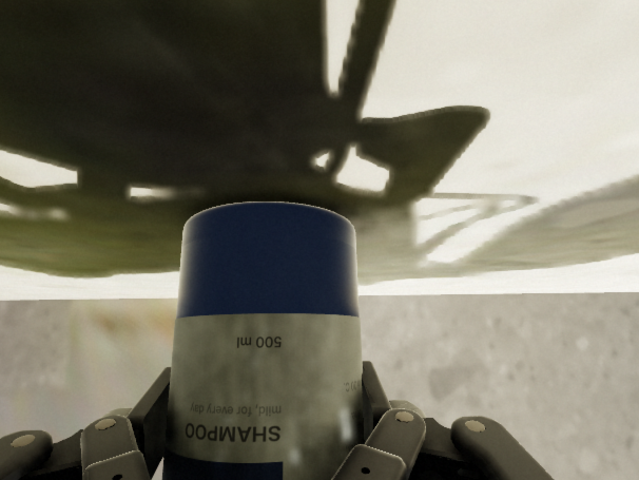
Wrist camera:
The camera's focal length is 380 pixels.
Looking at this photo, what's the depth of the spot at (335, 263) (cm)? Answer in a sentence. The range from the camera to the spot at (335, 263) is 13.4 centimetres.
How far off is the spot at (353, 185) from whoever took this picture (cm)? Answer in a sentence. The spot at (353, 185) sits 12.1 centimetres from the camera.
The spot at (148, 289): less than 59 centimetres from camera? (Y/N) Y
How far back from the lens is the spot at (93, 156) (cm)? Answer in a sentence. The spot at (93, 156) lies at roughly 10.0 centimetres from the camera.
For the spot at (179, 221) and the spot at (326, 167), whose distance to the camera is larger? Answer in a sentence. Measured from the camera, the farther of the spot at (179, 221) and the spot at (326, 167) is the spot at (179, 221).
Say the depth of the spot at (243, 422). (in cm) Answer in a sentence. Seen from the camera, the spot at (243, 422) lies at a depth of 11.1 centimetres.
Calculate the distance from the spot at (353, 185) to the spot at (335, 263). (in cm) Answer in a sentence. The spot at (335, 263) lies at a distance from the spot at (353, 185) of about 2.9 centimetres.
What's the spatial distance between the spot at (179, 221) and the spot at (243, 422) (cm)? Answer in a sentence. From the spot at (179, 221) to the spot at (243, 422) it is 8.2 centimetres.
